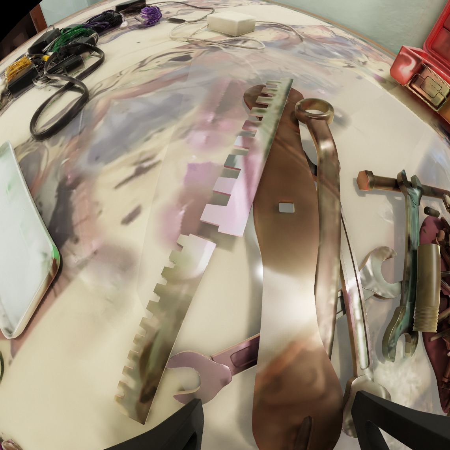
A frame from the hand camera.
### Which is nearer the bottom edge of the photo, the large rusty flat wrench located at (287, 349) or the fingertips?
The fingertips are closer to the bottom edge than the large rusty flat wrench located at (287, 349).

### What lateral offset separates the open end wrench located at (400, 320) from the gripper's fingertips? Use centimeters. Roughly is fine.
About 8 cm to the right, I think.

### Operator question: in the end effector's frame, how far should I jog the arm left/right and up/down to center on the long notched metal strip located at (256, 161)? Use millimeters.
The in-plane displacement from the gripper axis to the long notched metal strip located at (256, 161) amounts to 10 mm to the left and 115 mm up.

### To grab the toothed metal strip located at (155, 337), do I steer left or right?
Confirmed: left.

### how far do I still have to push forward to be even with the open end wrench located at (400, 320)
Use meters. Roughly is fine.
0.03 m along the approach axis.

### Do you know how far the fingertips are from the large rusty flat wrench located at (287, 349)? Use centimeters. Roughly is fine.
About 3 cm from the large rusty flat wrench located at (287, 349).

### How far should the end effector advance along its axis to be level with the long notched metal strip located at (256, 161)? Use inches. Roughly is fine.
2 in or so.

